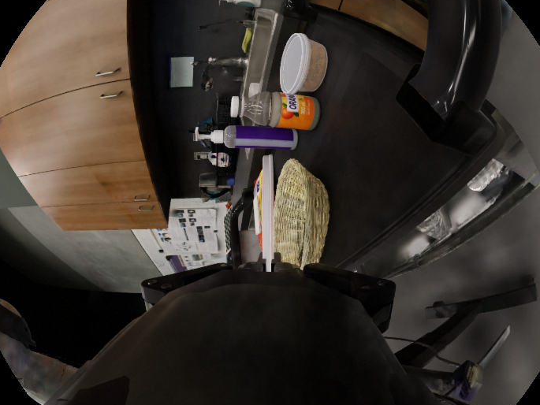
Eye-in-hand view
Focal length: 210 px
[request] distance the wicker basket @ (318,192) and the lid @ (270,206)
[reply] 168 mm
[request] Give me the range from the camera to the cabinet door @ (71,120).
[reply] 662 mm
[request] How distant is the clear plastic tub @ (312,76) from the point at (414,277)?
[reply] 1133 mm
